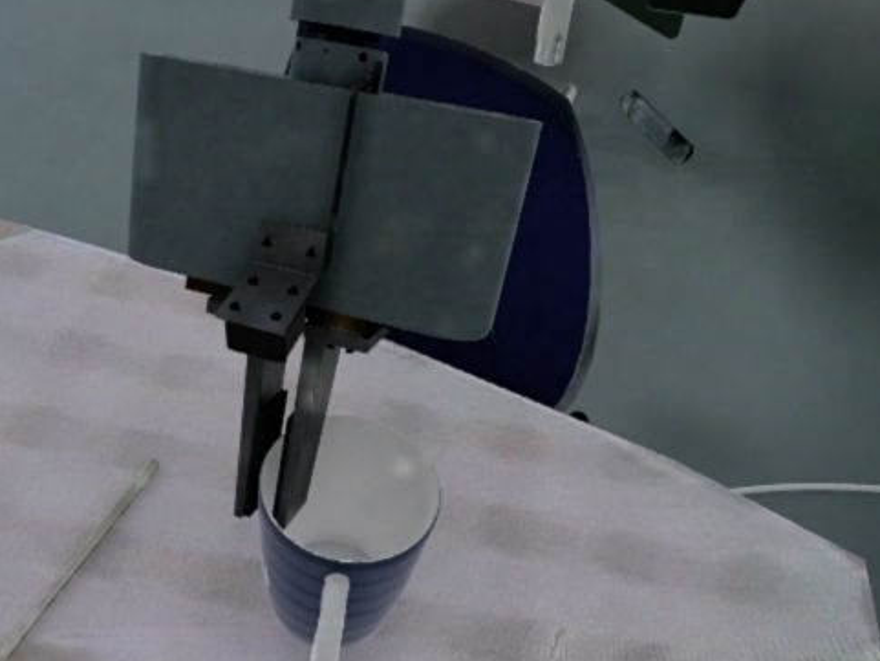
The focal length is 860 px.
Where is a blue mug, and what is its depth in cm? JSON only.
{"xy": [363, 462], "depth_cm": 41.1}
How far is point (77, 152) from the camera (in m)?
2.108
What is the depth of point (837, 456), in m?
1.670
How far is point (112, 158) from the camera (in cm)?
210.9
